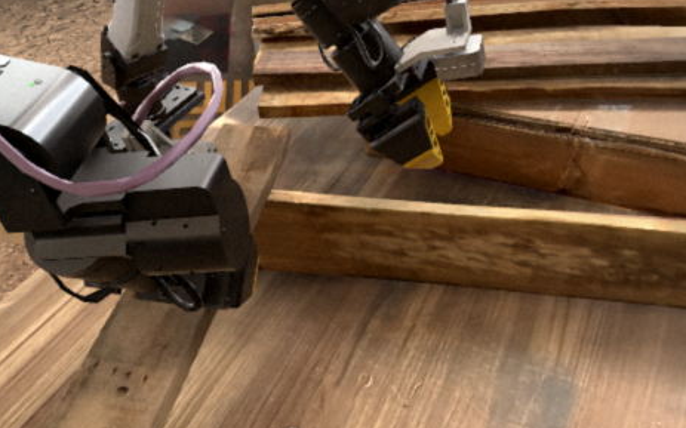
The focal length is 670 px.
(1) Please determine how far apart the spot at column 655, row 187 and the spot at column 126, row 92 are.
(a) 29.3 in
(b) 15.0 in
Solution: a
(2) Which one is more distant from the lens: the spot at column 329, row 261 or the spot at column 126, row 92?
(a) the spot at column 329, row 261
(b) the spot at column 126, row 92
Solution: b
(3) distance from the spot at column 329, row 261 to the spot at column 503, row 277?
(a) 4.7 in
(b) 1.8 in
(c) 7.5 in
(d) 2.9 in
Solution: c
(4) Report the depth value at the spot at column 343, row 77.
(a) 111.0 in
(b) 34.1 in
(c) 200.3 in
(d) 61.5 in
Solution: b
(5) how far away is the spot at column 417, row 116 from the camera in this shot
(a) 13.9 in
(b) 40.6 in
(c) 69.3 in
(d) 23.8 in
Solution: d
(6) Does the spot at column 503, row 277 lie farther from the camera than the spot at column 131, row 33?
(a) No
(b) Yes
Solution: a
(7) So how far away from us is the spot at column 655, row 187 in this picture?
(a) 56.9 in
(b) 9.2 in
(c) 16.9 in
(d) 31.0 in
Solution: d
